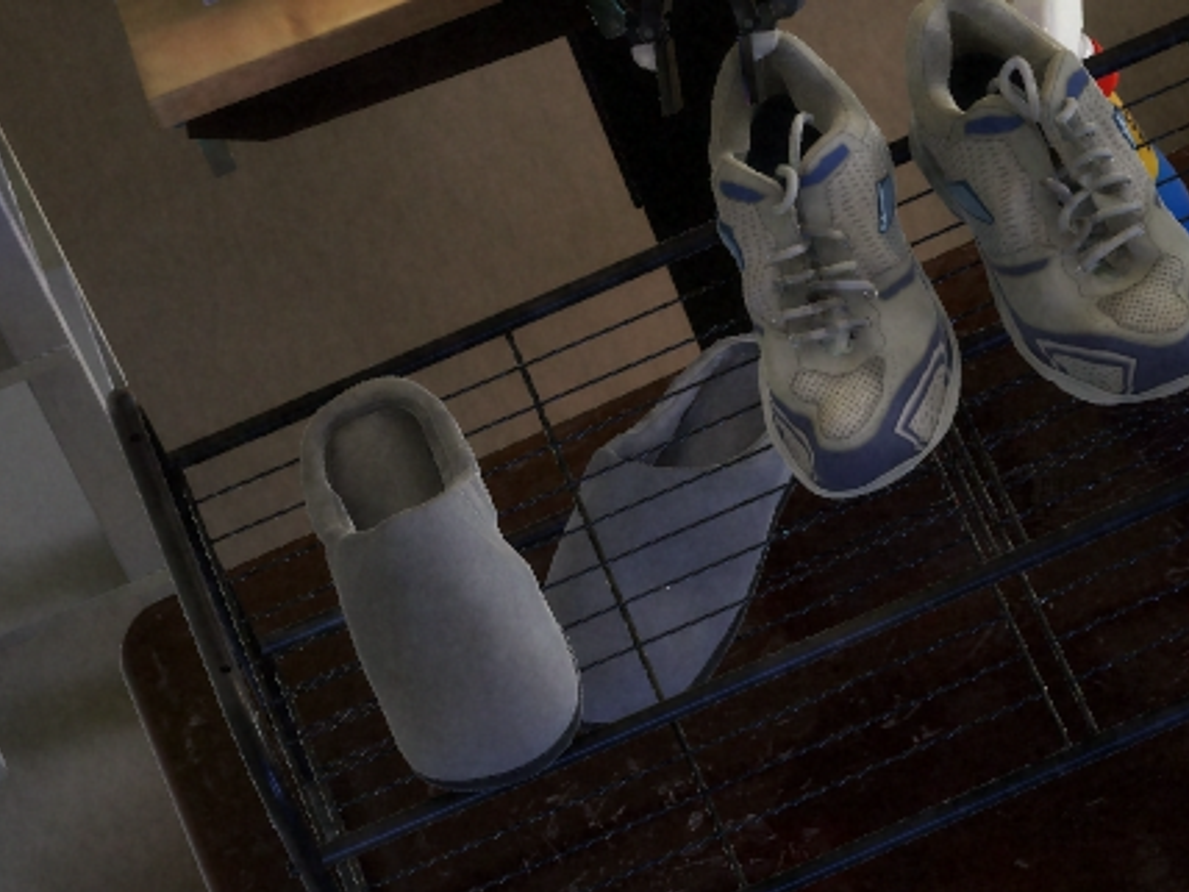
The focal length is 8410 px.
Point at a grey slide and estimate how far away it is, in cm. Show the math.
Position in the image: (415, 557)
Endpoints: (350, 627), (510, 547)
Size in pixels = √((510 − 350)² + (627 − 547)²) = 179 px
Physical size ≈ 9.3 cm
Depth = focal length × physical size ÷ size in pixels = 8410 × 9.3 ÷ 179 = 436.9 cm
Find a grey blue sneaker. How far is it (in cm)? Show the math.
Position in the image: (845, 326)
Endpoints: (741, 282), (906, 241)
Size in pixels = √((906 − 741)² + (282 − 241)²) = 170 px
Physical size ≈ 9.0 cm
Depth = focal length × physical size ÷ size in pixels = 8410 × 9.0 ÷ 170 = 445.2 cm
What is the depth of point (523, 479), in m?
4.852
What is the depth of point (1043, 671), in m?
4.678
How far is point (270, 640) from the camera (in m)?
4.643
